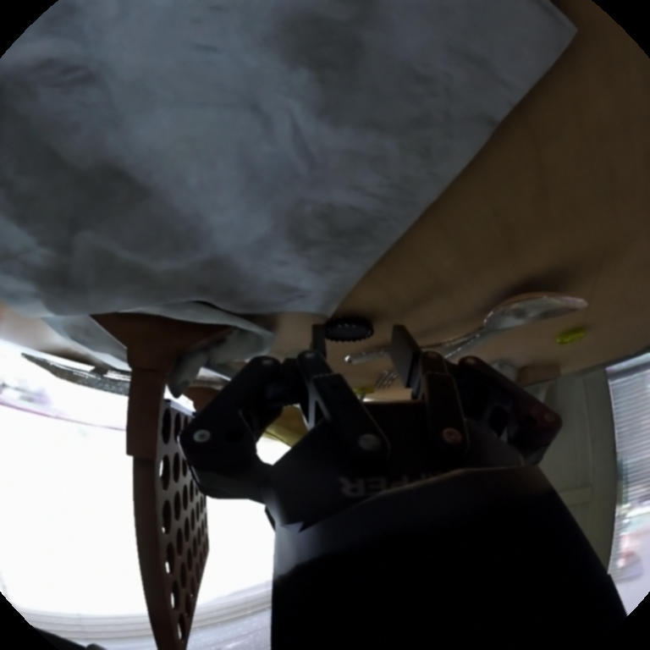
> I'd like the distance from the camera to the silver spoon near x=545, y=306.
Approximately 14.2 centimetres.
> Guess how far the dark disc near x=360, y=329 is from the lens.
Approximately 17.8 centimetres.
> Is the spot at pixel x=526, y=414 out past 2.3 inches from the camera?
Yep.
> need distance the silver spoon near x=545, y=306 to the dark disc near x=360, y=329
Approximately 12.0 centimetres.
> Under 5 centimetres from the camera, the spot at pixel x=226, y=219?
Nope.
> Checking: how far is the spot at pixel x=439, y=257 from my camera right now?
Approximately 11.4 centimetres.
